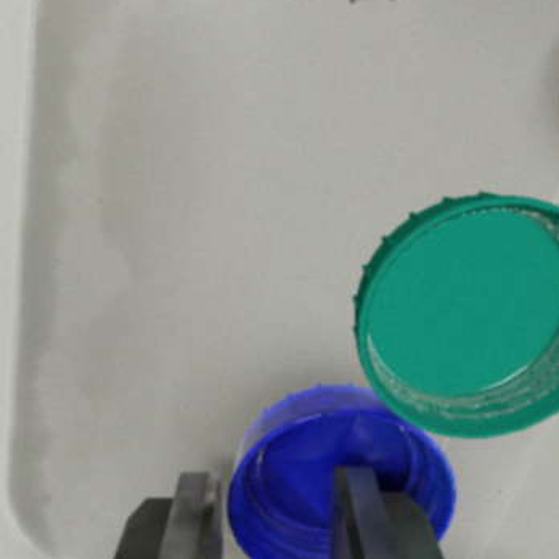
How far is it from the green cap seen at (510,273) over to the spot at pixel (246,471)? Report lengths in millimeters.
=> Around 62 mm, point to point.
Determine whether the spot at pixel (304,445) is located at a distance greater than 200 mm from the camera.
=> No
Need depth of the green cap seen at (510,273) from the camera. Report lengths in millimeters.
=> I'd estimate 85 mm.
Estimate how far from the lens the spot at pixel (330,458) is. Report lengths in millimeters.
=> The depth is 96 mm.
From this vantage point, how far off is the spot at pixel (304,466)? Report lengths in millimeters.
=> Looks like 96 mm.
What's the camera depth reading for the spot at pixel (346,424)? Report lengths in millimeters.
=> 94 mm from the camera.
